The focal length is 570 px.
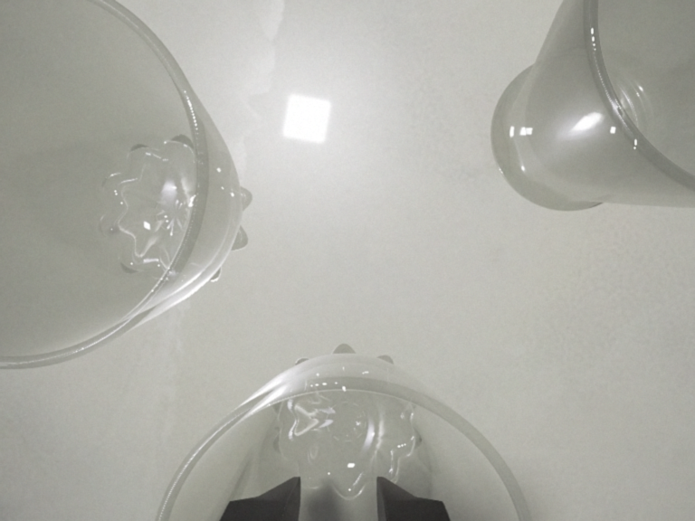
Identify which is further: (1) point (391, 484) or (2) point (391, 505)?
(1) point (391, 484)

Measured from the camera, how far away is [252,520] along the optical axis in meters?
0.110

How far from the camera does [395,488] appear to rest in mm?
134

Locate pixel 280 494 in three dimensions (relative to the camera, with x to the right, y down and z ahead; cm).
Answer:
(-1.5, 5.2, 12.7)

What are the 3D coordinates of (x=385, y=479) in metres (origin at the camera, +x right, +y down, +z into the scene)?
(0.010, 0.056, 0.147)

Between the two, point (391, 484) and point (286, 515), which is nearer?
point (286, 515)

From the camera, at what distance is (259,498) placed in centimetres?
12.2

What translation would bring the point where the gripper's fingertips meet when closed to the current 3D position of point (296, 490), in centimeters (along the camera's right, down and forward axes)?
(-1.0, -0.4, -1.5)

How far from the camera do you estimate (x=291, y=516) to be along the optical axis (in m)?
0.127

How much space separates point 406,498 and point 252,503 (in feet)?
0.107

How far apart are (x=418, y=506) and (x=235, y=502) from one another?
38 mm

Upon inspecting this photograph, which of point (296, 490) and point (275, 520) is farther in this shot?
point (296, 490)

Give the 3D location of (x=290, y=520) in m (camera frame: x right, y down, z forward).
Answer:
(-0.012, 0.056, 0.123)

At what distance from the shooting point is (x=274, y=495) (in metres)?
0.126

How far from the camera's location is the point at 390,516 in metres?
0.112

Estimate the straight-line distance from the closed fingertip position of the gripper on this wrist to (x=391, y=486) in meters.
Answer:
0.022

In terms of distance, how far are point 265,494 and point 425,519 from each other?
3.7 cm

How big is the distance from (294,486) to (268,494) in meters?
0.011

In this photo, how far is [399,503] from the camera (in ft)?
0.389

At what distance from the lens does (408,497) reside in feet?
0.406

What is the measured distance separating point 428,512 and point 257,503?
0.035 metres

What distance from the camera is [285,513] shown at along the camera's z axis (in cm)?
11.3
